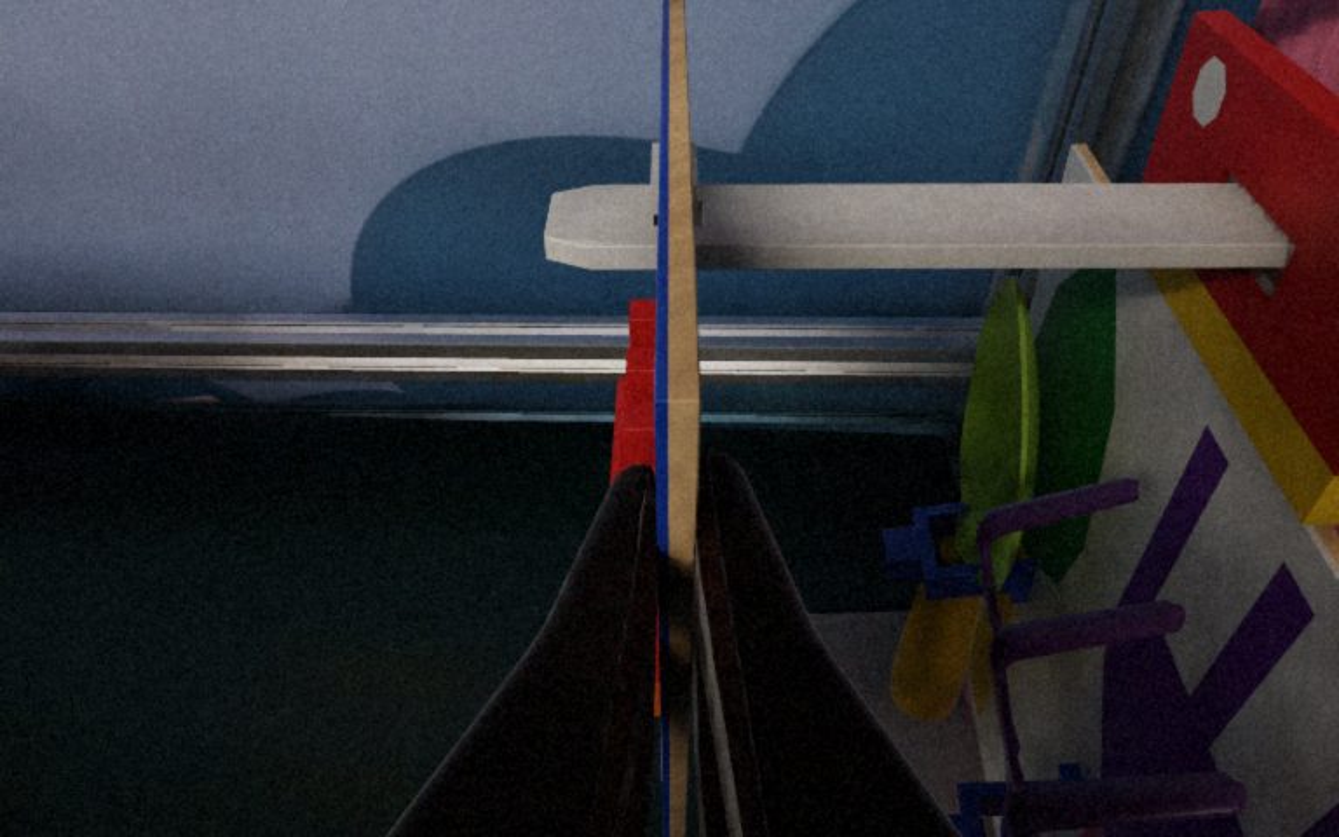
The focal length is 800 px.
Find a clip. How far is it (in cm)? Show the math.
Location: (938, 583)
Edges: (925, 505), (937, 599)
Apparent size = √((937 - 925)² + (599 - 505)²) = 95 px
Real size ≈ 3.3 cm
Distance from the camera = focal length × real size / apparent size = 800 × 3.3 / 95 = 27.8 cm
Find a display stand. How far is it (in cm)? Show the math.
Location: (1019, 231)
Edges: (703, 225), (1281, 228)
Apparent size = √((1281 - 703)² + (228 - 225)²) = 578 px
Real size ≈ 9.0 cm
Distance from the camera = focal length × real size / apparent size = 800 × 9.0 / 578 = 12.5 cm
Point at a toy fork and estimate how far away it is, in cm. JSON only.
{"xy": [1109, 804], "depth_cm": 12.0}
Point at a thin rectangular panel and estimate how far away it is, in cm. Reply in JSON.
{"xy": [673, 412], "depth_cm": 6.8}
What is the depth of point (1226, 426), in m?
0.142
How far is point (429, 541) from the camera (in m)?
0.477
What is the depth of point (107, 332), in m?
0.483
